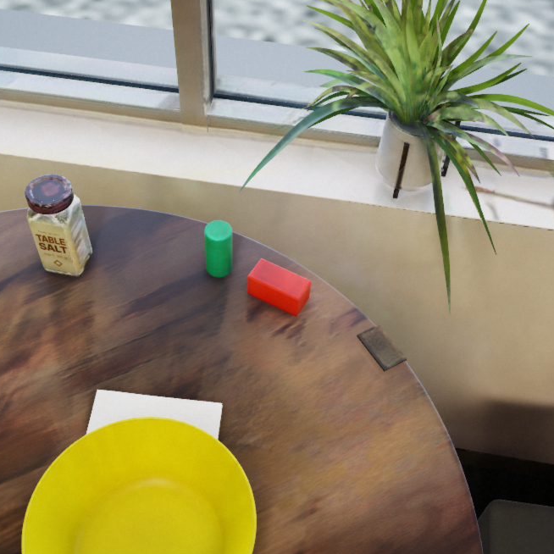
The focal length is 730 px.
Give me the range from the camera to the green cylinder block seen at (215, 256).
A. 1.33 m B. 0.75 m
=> B. 0.75 m
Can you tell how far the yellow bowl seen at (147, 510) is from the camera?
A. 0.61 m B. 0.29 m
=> A. 0.61 m
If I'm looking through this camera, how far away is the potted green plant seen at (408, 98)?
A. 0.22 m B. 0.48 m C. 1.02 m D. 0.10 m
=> C. 1.02 m
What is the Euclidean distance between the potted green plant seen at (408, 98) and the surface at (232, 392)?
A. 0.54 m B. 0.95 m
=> A. 0.54 m
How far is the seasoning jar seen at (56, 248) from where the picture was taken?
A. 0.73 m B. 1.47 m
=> A. 0.73 m
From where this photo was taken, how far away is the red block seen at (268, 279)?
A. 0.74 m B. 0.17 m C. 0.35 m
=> A. 0.74 m
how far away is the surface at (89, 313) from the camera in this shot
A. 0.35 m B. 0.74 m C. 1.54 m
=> B. 0.74 m
